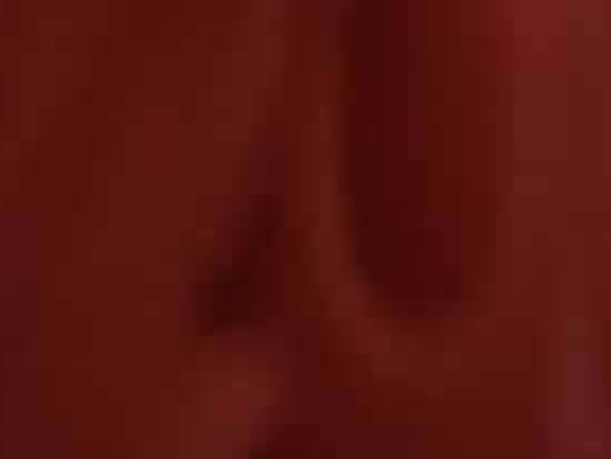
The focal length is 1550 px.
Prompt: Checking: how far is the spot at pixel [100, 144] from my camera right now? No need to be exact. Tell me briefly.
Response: It's roughly 4 cm from the lens.

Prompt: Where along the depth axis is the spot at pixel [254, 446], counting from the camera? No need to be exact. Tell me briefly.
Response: Looks like 4 cm.

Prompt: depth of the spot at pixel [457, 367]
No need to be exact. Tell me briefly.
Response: Looks like 4 cm.

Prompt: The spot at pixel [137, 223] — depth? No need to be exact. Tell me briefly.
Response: About 4 cm.

